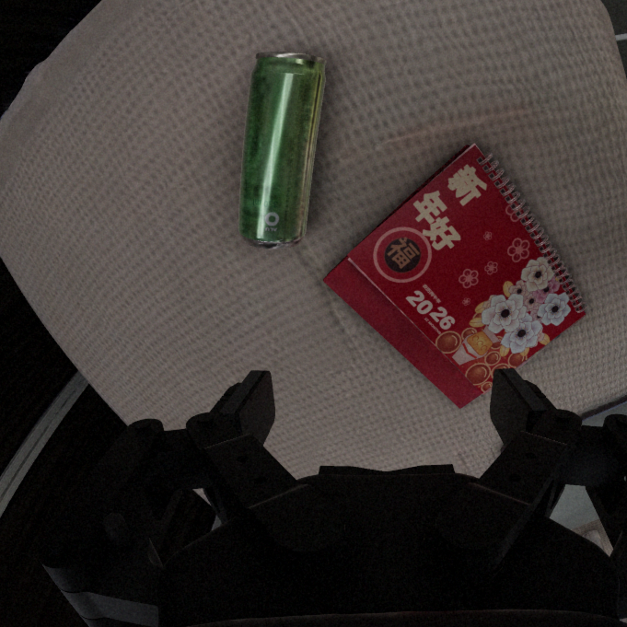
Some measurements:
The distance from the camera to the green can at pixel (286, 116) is 24.1 cm.
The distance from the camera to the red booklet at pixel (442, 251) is 30.5 cm.
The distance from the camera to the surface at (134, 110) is 30.0 cm.
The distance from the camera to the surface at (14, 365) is 58.9 cm.
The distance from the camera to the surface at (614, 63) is 20.7 cm.
